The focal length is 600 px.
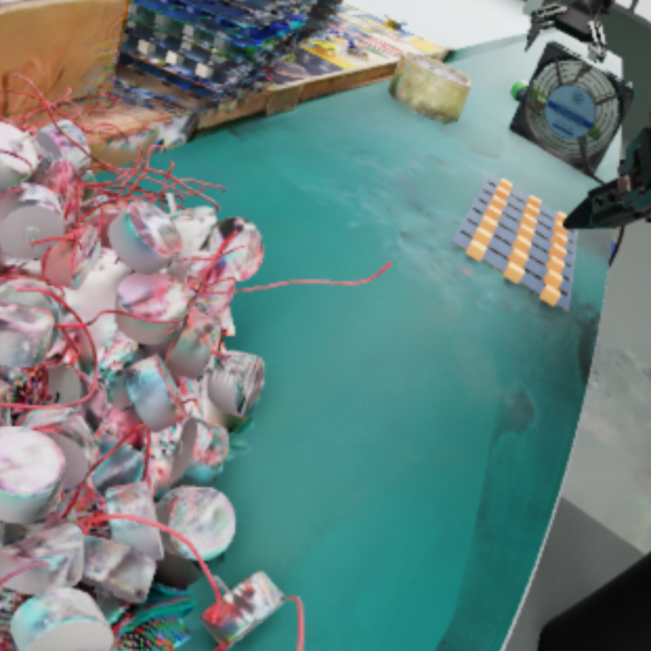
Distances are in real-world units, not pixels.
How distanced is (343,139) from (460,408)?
274 mm

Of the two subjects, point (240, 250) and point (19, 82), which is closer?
point (240, 250)

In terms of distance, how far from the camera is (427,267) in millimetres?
377

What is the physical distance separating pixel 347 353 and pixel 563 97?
51.6 cm

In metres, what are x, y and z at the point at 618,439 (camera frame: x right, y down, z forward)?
(0.843, 0.346, 1.592)

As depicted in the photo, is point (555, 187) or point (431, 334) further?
point (555, 187)

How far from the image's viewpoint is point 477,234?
41.9 centimetres

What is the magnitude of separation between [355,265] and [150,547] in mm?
225

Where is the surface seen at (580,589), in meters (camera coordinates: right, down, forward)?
(0.416, 0.423, 0.855)

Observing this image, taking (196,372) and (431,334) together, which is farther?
(431,334)

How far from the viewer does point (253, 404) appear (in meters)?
0.237

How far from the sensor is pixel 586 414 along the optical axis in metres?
1.624

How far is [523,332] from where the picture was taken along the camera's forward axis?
363 mm

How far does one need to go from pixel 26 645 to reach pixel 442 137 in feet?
1.820

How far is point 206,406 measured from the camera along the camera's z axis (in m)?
0.224

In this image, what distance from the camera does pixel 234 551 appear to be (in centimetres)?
19.7

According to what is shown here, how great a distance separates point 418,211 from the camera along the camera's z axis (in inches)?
16.99
